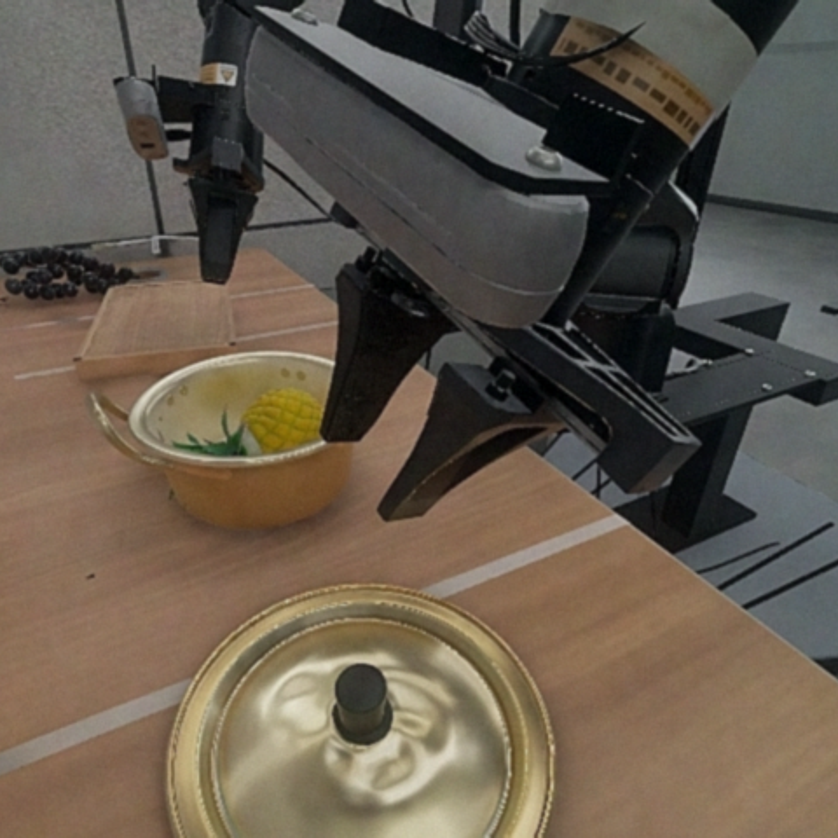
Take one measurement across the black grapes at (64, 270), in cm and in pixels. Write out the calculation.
Real size ~ 6.6 cm
Endpoints: (62, 248), (67, 296)
Apparent size = sqrt((67 - 62)**2 + (296 - 248)**2) = 48 px
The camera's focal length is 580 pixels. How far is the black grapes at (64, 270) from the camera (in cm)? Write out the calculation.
Depth = focal length * real size / apparent size = 580 * 6.6 / 48 = 79.8 cm
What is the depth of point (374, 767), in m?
0.244
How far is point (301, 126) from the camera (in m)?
0.143
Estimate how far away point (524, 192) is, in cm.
9.9
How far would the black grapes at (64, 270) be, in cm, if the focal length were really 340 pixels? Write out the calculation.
Depth = focal length * real size / apparent size = 340 * 6.6 / 48 = 46.8 cm
